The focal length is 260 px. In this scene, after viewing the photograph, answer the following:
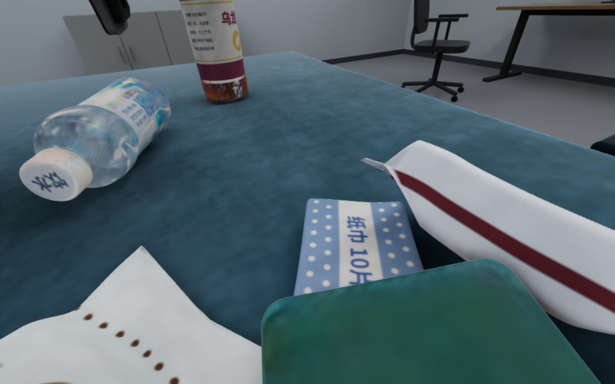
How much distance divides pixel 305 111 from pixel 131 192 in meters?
0.21

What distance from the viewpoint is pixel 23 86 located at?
532 millimetres

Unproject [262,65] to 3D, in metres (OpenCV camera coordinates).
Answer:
(-0.105, -0.294, 0.612)

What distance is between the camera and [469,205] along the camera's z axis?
0.271 feet

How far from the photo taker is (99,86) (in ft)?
1.66

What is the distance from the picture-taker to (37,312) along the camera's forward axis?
122mm

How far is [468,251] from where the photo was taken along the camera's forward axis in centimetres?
8.1

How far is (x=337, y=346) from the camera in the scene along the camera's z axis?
5.7cm

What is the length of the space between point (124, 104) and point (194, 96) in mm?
215

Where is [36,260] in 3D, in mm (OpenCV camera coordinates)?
(-152, 38, 149)

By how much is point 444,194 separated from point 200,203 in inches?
6.10

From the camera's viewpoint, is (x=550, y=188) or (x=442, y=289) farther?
(x=550, y=188)

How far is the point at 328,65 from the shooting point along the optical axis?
1.893 feet

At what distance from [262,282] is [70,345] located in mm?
70

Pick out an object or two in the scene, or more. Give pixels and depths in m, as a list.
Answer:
- clear water bottle (107, 132): 0.184 m
- brown tea bottle (220, 56): 0.341 m

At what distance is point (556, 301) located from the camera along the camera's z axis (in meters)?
0.07

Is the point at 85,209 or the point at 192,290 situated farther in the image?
the point at 85,209

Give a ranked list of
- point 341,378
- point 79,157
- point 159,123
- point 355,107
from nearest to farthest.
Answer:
1. point 341,378
2. point 79,157
3. point 159,123
4. point 355,107
